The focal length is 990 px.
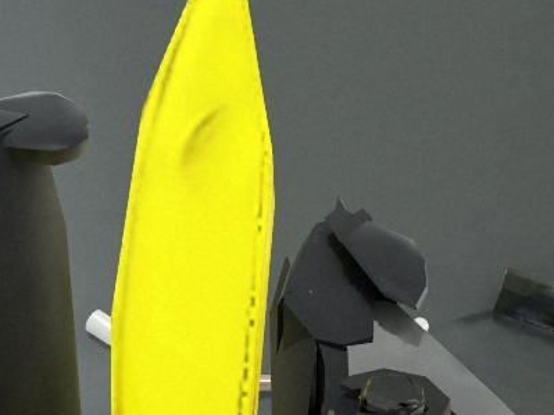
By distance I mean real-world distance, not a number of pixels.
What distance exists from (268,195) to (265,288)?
0.039 ft

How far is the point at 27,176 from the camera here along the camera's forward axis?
0.322ft

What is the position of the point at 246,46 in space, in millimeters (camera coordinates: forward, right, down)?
(136, -4, -22)

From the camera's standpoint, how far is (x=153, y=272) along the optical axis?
4.77 inches

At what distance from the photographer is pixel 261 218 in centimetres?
12.6

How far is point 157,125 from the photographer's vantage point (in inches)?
5.11

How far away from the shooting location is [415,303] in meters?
0.10

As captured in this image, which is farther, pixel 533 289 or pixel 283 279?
pixel 533 289

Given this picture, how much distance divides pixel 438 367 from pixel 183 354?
3.4 centimetres

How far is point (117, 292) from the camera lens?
0.12m

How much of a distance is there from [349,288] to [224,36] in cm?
4.5

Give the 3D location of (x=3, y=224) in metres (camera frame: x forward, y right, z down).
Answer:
(0.094, -0.026, 0.002)

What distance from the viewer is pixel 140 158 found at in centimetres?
12.7

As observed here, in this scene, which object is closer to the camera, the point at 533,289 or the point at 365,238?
the point at 365,238

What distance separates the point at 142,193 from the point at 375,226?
31 millimetres

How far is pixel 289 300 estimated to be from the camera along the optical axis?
0.11 metres

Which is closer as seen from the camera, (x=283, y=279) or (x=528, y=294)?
(x=283, y=279)
